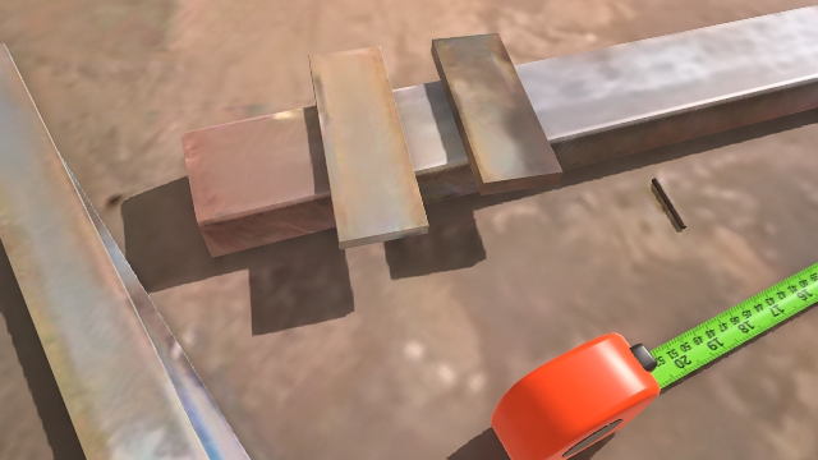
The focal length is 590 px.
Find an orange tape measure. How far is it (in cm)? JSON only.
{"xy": [569, 408], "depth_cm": 25.4}
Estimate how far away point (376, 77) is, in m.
0.399
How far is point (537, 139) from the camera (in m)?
0.367
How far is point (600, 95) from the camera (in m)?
0.411
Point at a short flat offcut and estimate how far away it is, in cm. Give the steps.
Position in the image: (386, 189)
Endpoints: (323, 152), (404, 139)
Apparent span = sqrt((404 - 323)^2 + (152 - 139)^2) = 82 px
Physical span: about 5.1 cm
Distance = focal length * physical span / apparent span = 590 * 5.1 / 82 = 36.7 cm
